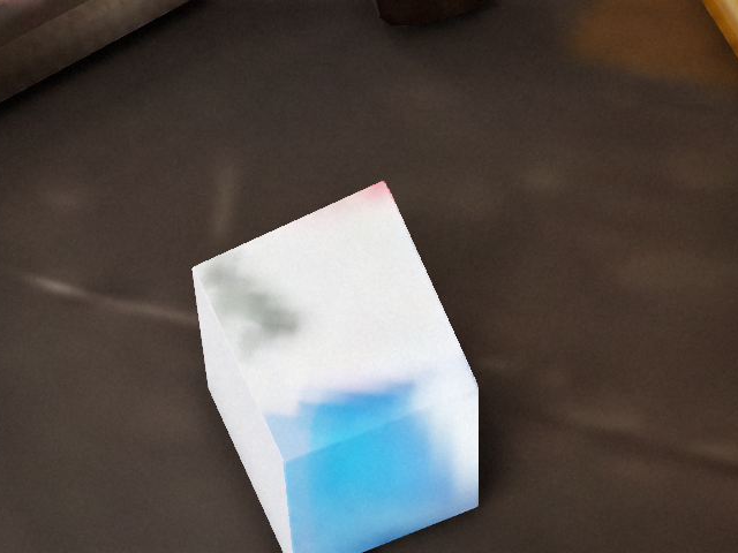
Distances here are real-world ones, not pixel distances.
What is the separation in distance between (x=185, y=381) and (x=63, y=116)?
7.0cm

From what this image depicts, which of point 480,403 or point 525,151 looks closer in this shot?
point 480,403

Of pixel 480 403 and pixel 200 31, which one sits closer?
pixel 480 403

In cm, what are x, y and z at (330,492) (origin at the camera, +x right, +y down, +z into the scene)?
(-0.6, 3.6, 44.8)

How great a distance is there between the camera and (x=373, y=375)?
0.45 m

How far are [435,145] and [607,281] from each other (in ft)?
0.15

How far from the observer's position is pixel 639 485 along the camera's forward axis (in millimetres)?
474

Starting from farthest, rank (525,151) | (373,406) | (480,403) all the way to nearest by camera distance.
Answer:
(525,151) → (480,403) → (373,406)

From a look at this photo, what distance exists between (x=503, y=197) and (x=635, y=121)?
32mm

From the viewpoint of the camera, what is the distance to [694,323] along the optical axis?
496 mm

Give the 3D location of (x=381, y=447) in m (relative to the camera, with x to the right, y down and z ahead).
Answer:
(0.002, 0.028, 0.444)

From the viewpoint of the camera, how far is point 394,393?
1.454 feet

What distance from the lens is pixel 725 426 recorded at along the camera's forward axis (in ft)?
1.58

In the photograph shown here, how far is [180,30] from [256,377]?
0.394 feet

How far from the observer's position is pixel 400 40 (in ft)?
1.77

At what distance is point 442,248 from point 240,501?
67 millimetres

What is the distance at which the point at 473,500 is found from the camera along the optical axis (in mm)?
469

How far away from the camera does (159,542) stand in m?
0.47

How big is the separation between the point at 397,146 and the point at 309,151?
0.67 inches

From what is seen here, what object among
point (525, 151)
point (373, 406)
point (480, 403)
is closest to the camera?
point (373, 406)

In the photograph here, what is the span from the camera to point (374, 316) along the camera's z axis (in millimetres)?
453

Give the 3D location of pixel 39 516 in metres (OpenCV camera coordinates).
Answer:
(-0.058, 0.042, 0.474)
